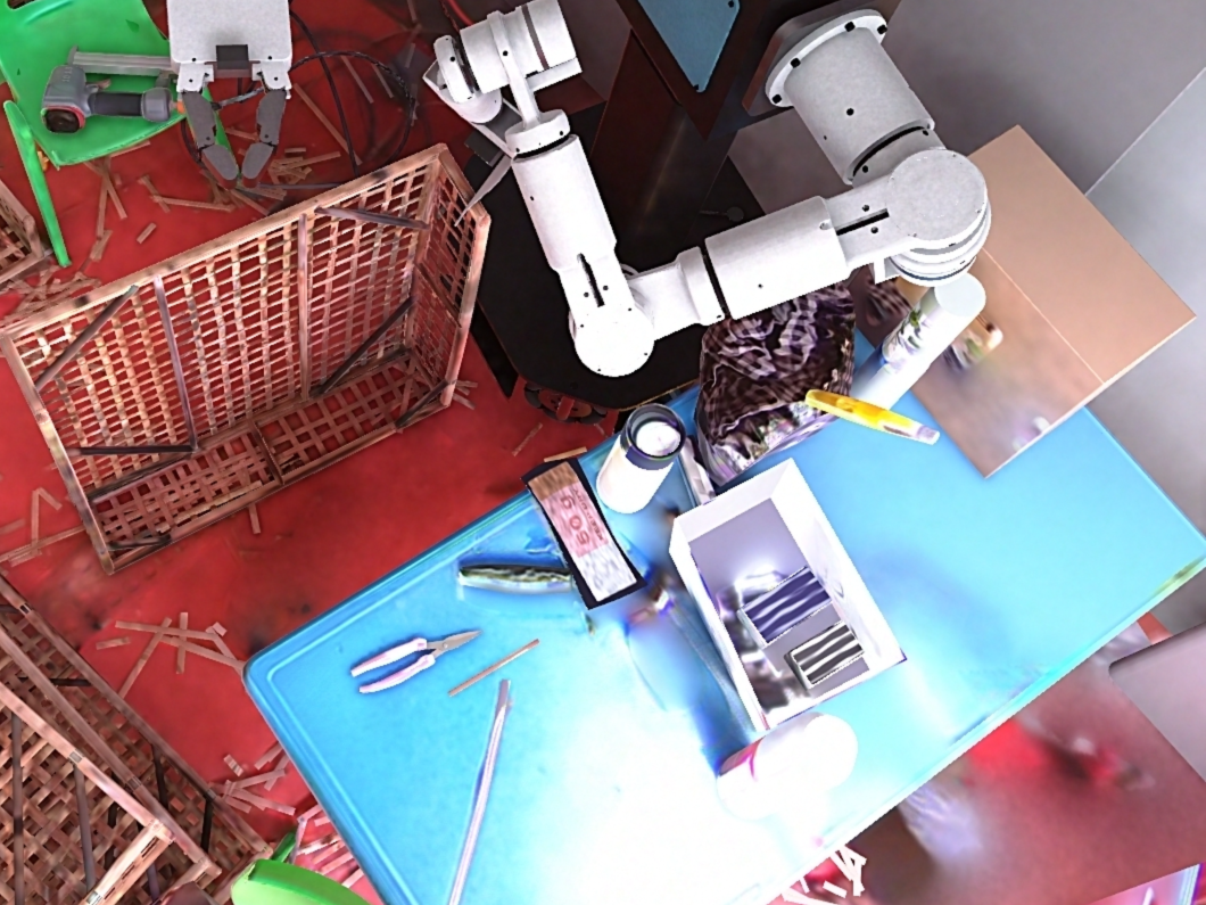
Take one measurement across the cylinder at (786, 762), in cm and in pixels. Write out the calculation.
Actual size ≈ 8.4 cm
Opposite edges: (772, 730), (802, 800)
Size in the image = √((802 − 772)² + (800 − 730)²) = 76 px
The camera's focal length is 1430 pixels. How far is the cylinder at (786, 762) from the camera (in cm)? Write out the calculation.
Distance = focal length × actual size ÷ size in the image = 1430 × 8.4 ÷ 76 = 158.1 cm
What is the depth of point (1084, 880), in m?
2.303
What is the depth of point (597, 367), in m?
1.522
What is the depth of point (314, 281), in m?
2.559
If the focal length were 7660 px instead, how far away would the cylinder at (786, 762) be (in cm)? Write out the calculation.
Distance = focal length × actual size ÷ size in the image = 7660 × 8.4 ÷ 76 = 846.6 cm
